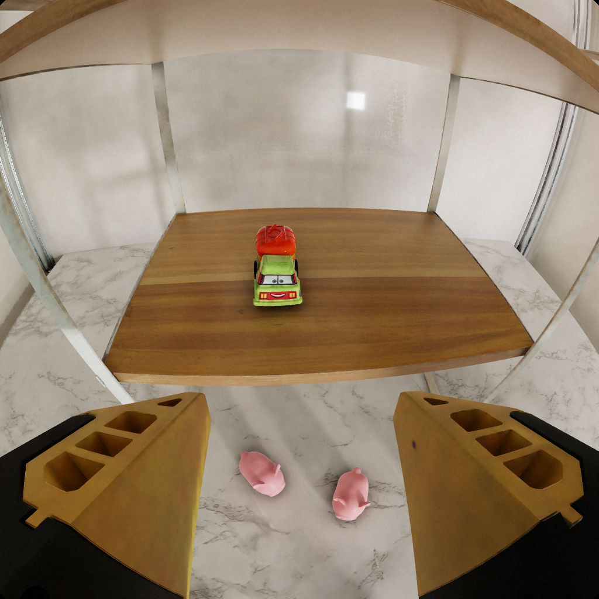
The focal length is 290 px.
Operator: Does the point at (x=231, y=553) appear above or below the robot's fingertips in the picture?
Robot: The point at (x=231, y=553) appears below the robot's fingertips in the picture.
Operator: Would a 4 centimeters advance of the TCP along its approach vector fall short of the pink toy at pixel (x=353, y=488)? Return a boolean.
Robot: True
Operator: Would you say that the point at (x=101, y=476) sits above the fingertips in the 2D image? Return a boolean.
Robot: False.
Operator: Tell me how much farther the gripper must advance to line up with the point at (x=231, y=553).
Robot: ~1 centimeter.
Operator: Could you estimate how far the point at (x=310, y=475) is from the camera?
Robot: ~24 centimeters.
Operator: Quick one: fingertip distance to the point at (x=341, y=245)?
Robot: ~18 centimeters.
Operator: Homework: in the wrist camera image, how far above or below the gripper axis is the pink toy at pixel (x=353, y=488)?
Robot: Down: 17 centimeters.
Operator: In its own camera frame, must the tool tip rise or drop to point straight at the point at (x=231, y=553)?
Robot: Down.
